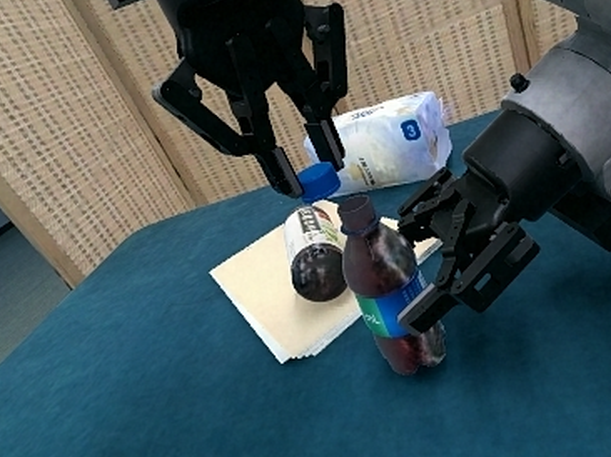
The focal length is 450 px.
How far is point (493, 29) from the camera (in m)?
1.06
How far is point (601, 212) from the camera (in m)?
0.32
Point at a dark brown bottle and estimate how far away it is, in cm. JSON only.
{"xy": [308, 222], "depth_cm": 53.3}
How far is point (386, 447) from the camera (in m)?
0.33
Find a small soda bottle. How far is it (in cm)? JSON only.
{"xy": [384, 277], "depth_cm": 31.9}
